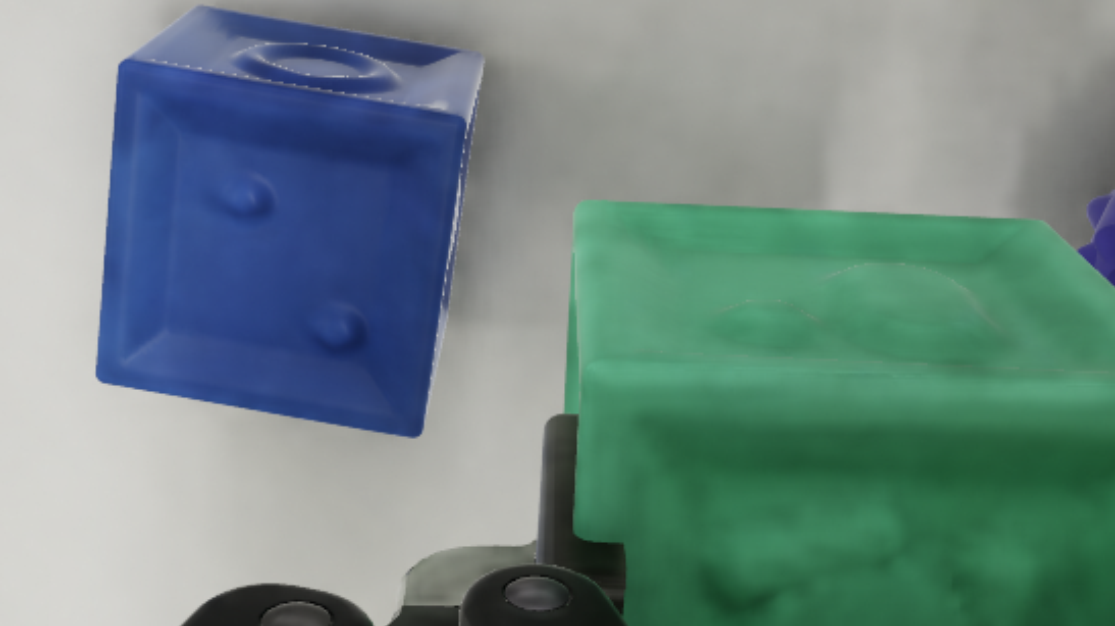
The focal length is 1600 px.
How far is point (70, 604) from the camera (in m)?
0.330
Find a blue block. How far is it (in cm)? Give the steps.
Pixel: (274, 129)
Endpoints: (108, 188), (456, 246)
Apparent size = sqrt((456 - 108)^2 + (246 - 188)^2) = 353 px
Physical size: about 5.4 cm
Depth = focal length * physical size / apparent size = 1600 * 5.4 / 353 = 24.5 cm
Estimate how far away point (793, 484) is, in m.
0.137
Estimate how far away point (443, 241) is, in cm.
24.7
